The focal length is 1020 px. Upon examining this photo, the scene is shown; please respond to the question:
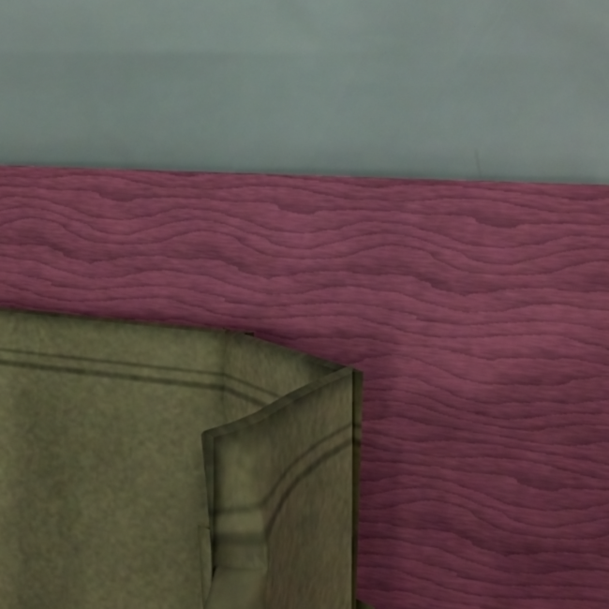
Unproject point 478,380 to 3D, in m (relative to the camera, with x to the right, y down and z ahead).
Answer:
(0.054, 0.024, 0.323)

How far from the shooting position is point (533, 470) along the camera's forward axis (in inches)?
12.68

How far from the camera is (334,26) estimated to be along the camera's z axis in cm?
39.6

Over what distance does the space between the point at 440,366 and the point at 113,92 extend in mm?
190

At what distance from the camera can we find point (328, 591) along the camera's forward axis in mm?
263

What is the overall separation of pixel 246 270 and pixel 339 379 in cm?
8.6

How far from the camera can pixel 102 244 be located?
0.351 m

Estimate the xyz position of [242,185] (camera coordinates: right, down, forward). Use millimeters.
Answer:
(-21, -39, 336)

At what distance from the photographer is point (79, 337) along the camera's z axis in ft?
1.153

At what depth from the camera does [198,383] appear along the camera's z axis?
0.342 metres

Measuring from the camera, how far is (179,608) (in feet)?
1.152

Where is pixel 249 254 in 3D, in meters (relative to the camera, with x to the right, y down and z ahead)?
(-0.018, -0.017, 0.338)

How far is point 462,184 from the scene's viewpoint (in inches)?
12.54

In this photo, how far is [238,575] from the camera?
0.650 feet

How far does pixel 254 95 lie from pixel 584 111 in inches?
5.07

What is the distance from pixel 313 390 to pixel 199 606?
0.134 meters

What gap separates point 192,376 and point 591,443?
0.129 metres

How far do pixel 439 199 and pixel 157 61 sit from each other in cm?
15.6
